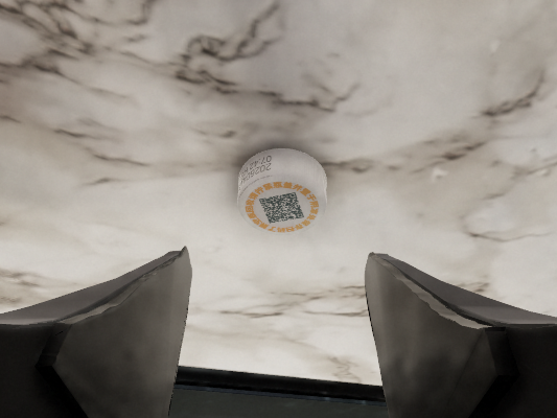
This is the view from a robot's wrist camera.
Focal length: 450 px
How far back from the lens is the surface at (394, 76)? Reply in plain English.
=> 12.6 centimetres.
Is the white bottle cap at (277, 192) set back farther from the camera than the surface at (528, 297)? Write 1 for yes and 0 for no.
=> 0
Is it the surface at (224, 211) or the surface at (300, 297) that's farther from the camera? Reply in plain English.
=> The surface at (300, 297) lies farther out.
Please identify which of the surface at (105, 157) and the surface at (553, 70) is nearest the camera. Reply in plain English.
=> That would be the surface at (553, 70).
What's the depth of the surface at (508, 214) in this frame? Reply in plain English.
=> It's roughly 16.5 centimetres from the lens.
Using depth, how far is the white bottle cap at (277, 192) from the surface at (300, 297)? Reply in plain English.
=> roughly 8.3 centimetres
